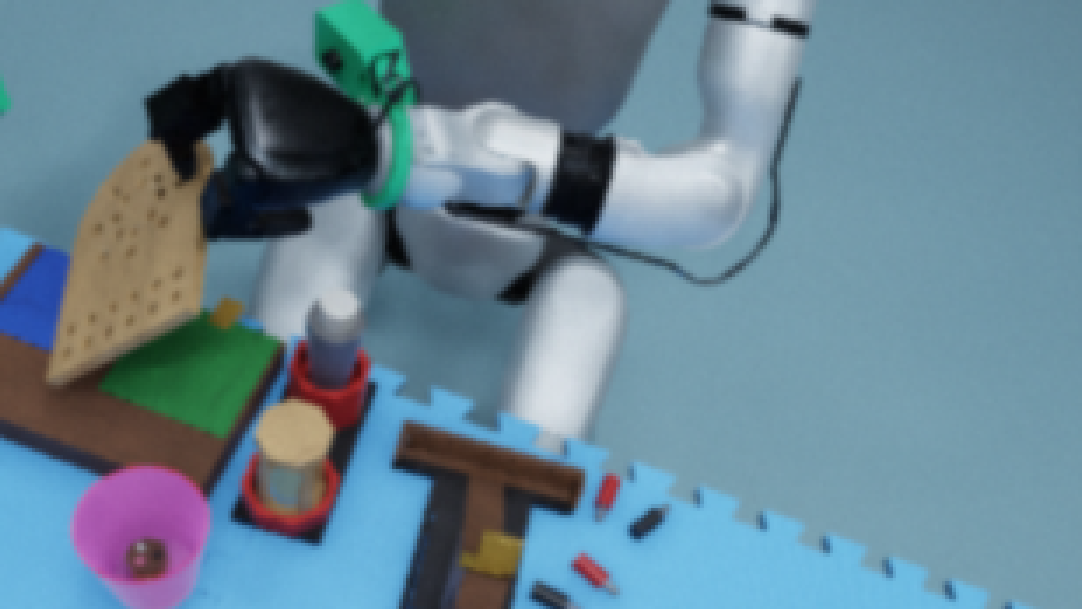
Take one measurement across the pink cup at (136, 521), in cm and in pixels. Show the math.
True size ≈ 8.1 cm
Edges: (98, 483), (195, 580)
Size in pixels = sqrt((195 - 98)^2 + (580 - 483)^2) = 137 px
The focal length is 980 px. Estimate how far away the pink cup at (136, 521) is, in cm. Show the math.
Distance from the camera = focal length * true size / size in pixels = 980 * 8.1 / 137 = 57.9 cm
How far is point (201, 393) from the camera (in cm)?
67.4
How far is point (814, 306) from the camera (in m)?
1.427
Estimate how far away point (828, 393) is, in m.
1.351
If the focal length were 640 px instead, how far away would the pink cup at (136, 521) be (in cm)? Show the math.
Distance from the camera = focal length * true size / size in pixels = 640 * 8.1 / 137 = 37.8 cm
